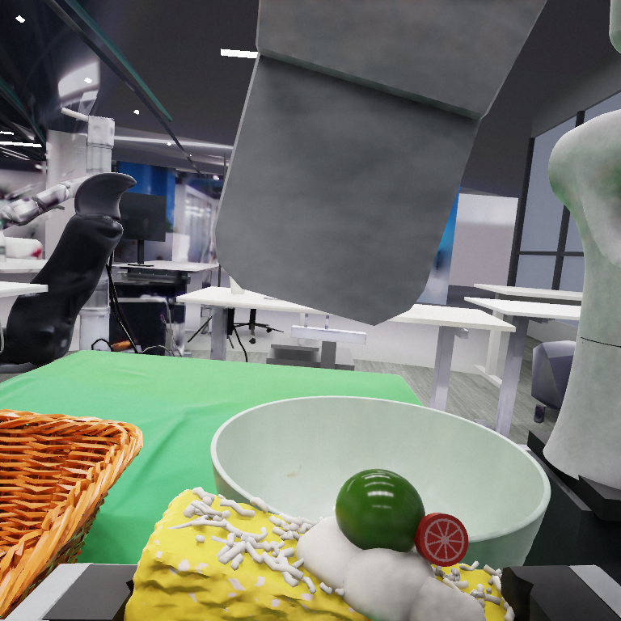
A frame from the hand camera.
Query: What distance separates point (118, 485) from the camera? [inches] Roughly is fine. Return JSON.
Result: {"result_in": 17}
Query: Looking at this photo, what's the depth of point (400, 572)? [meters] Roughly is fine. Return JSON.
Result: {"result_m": 0.07}
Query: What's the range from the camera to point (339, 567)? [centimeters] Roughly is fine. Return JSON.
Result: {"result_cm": 7}
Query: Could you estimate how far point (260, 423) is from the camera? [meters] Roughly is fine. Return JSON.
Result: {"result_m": 0.36}
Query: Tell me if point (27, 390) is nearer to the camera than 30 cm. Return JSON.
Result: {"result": false}
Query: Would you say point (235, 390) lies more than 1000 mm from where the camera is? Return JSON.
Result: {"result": false}
